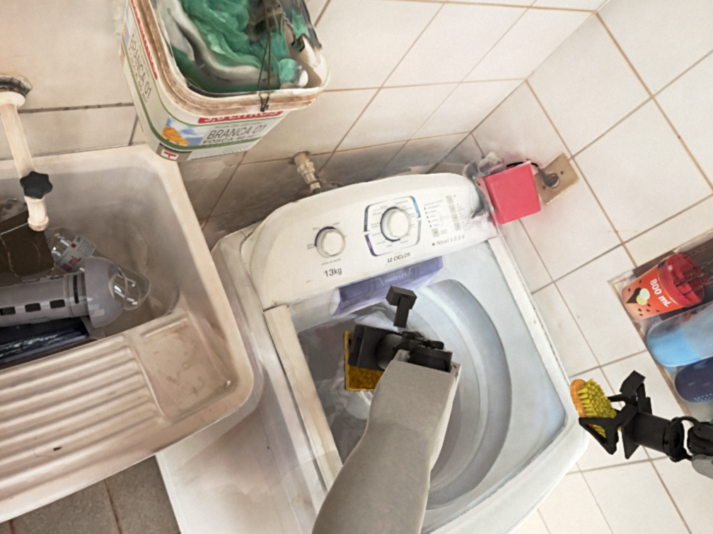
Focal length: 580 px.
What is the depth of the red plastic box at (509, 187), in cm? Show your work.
Actual size ≈ 11.4 cm
Endpoints: (504, 171), (520, 218)
Size in pixels = √((520 - 504)² + (218 - 171)²) = 50 px
Depth = focal length · actual size / size in pixels = 580 · 11.4 / 50 = 132.2 cm
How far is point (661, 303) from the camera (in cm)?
120.4
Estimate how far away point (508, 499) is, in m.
1.09
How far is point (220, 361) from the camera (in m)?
0.87
